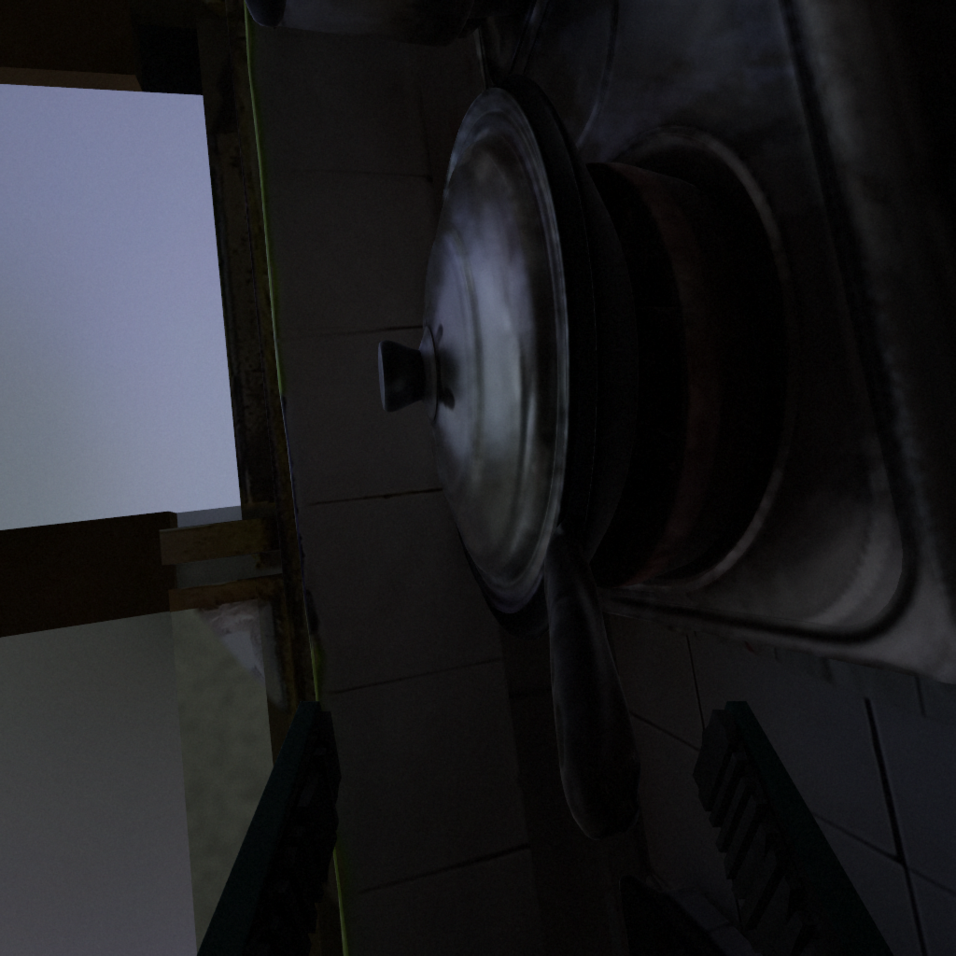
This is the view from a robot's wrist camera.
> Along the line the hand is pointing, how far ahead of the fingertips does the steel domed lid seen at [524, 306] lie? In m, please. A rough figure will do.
Approx. 0.15 m.
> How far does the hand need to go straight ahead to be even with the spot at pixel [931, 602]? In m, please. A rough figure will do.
0.05 m forward.
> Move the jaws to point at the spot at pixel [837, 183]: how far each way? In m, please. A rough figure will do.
0.11 m to the right and 0.11 m up.
